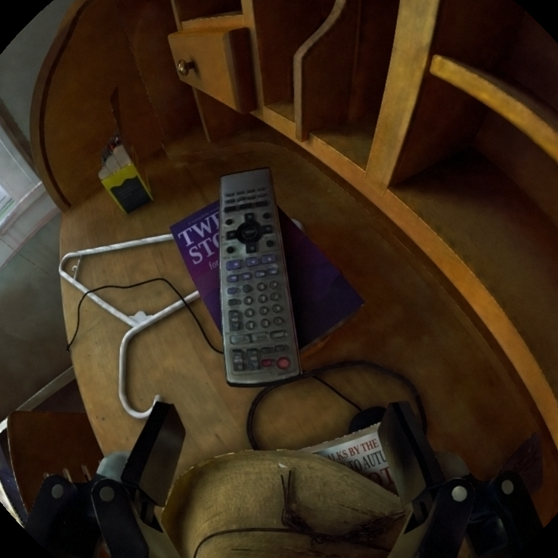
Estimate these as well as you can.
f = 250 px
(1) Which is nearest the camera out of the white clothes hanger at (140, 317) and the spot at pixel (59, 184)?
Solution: the white clothes hanger at (140, 317)
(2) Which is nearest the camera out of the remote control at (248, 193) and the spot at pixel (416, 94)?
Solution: the spot at pixel (416, 94)
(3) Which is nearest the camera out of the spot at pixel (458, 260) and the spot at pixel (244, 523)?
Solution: the spot at pixel (458, 260)
